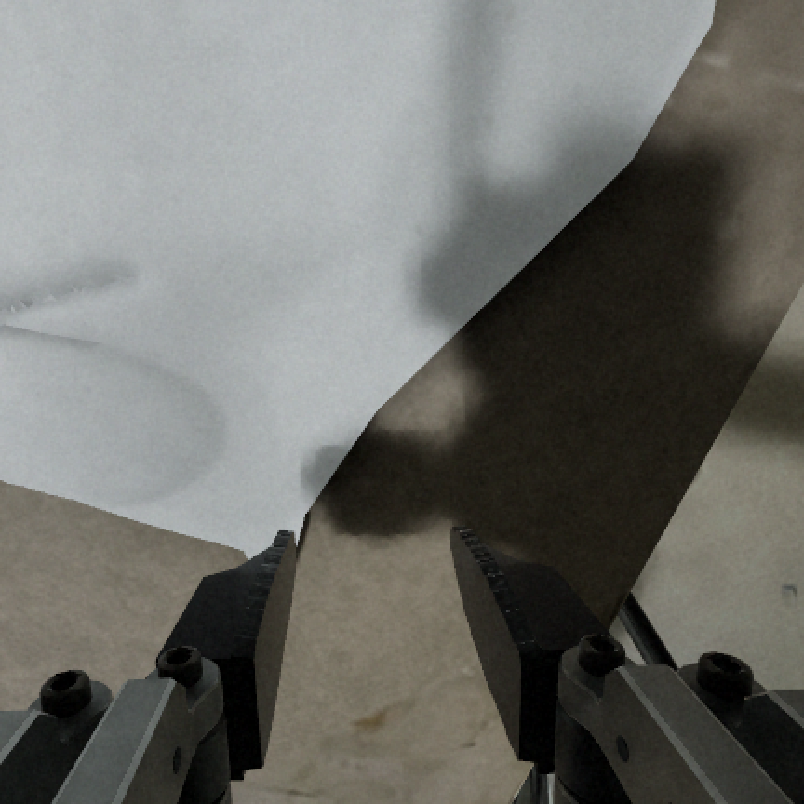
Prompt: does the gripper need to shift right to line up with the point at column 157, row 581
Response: nope

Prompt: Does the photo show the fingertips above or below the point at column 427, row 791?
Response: above

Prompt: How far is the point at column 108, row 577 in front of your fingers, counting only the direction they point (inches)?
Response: 2.2 inches

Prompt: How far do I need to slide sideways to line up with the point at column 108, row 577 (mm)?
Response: 93 millimetres left

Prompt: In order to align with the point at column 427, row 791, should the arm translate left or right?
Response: right

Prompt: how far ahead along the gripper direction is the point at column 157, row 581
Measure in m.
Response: 0.056 metres

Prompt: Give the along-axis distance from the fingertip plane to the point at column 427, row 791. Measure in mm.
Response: 89 millimetres

